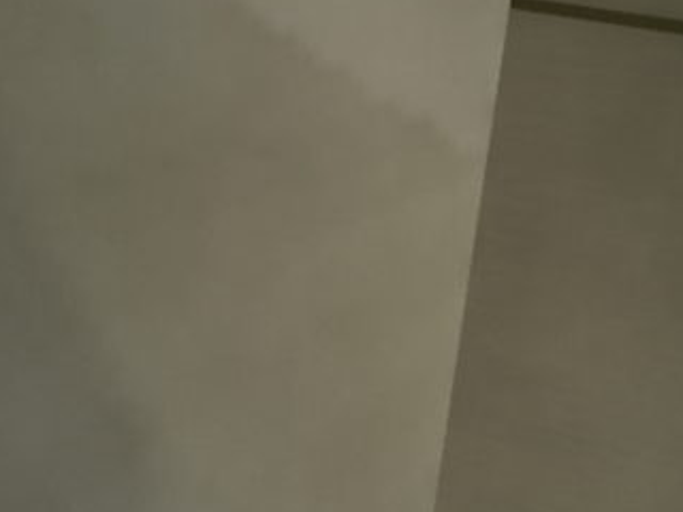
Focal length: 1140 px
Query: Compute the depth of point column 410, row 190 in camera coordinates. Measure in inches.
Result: 4.5 inches
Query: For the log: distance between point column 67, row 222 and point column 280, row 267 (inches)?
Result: 1.1 inches
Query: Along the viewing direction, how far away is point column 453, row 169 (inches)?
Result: 4.9 inches
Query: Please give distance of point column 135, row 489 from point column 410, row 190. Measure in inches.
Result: 1.8 inches
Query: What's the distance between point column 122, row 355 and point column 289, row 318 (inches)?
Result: 0.9 inches
